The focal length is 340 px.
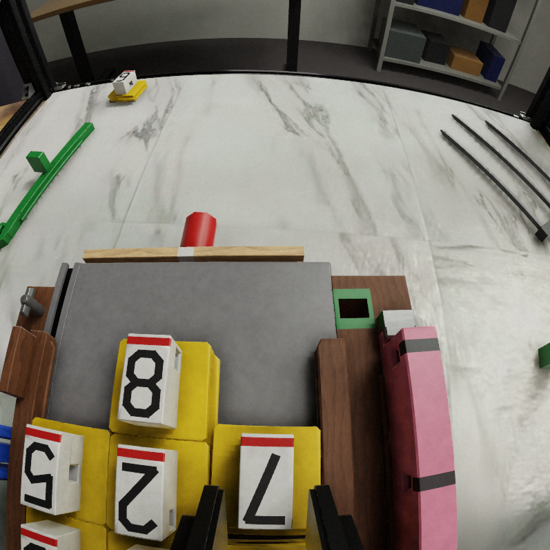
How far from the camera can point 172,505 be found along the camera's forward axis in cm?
11.4

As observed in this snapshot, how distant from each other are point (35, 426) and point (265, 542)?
0.372 ft

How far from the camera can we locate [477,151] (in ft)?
1.298

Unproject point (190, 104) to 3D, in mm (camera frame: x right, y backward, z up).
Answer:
(-115, -420, 235)

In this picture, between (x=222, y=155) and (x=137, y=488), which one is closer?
(x=137, y=488)

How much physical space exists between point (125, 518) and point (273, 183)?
31.3 centimetres

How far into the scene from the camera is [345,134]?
1.281 ft

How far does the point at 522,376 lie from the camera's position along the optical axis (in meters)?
0.243

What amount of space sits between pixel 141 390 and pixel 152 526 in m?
0.055

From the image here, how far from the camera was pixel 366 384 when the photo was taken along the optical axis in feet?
0.532

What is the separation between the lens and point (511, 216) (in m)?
0.338

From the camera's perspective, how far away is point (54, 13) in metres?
1.010

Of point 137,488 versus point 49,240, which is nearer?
point 137,488

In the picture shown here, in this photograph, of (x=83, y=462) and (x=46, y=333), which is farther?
(x=46, y=333)

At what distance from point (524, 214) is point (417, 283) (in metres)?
0.206

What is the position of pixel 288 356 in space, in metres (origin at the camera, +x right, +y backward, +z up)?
(0.007, -0.169, -0.041)

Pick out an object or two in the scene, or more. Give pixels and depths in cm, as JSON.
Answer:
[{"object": "pink bar", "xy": [428, 452], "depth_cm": 11.6}, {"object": "tile", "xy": [150, 380], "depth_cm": 12.7}]

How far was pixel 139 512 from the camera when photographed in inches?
3.93
